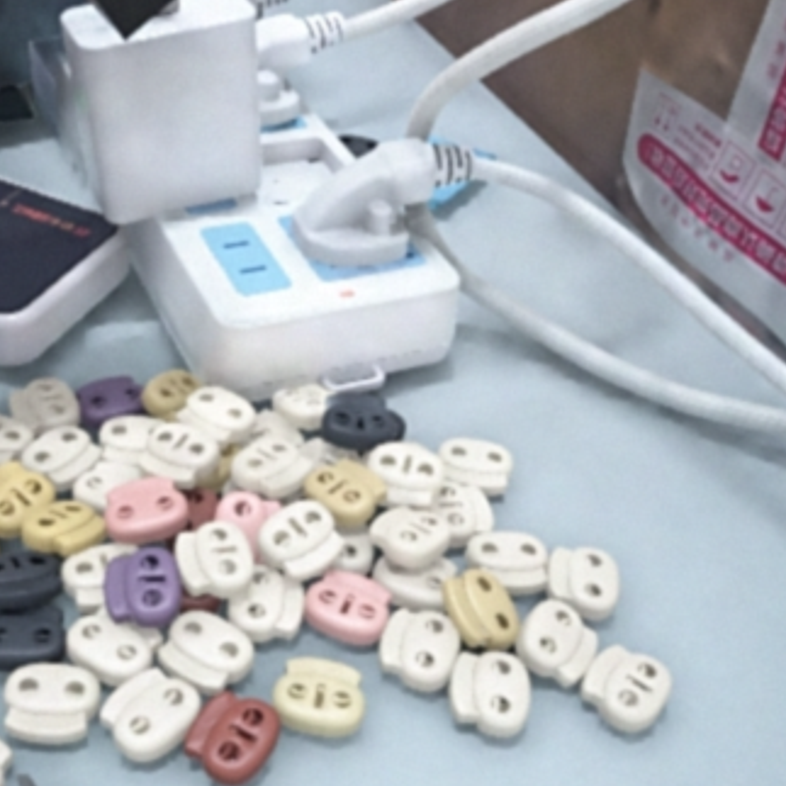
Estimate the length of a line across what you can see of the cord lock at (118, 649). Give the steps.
True size ≈ 1.9 cm
Edges: (73, 626), (150, 665)
Size in the image = sqrt((150 - 73)^2 + (665 - 626)^2) = 86 px
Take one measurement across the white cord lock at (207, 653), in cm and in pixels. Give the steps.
True size ≈ 1.9 cm
Edges: (167, 631), (245, 674)
Size in the image = sqrt((245 - 167)^2 + (674 - 631)^2) = 89 px
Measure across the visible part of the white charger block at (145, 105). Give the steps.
True size ≈ 5.0 cm
Edges: (78, 118), (257, 86)
Size in the image = sqrt((257 - 78)^2 + (118 - 86)^2) = 182 px
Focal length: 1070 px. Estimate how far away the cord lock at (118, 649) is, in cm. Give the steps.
Distance from the camera = focal length * true size / size in the image = 1070 * 1.9 / 86 = 23.6 cm
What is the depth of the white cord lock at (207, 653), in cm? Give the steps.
Distance from the camera = focal length * true size / size in the image = 1070 * 1.9 / 89 = 22.8 cm
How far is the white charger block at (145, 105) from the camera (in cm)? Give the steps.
Distance from the camera = focal length * true size / size in the image = 1070 * 5.0 / 182 = 29.4 cm
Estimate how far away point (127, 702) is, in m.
0.220
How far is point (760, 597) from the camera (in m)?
0.261
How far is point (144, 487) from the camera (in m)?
0.255
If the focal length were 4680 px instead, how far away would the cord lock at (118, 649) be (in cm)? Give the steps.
Distance from the camera = focal length * true size / size in the image = 4680 * 1.9 / 86 = 103.4 cm
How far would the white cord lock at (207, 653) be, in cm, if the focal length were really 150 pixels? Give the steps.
Distance from the camera = focal length * true size / size in the image = 150 * 1.9 / 89 = 3.2 cm
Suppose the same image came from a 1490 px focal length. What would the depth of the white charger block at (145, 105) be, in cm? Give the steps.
Distance from the camera = focal length * true size / size in the image = 1490 * 5.0 / 182 = 40.9 cm
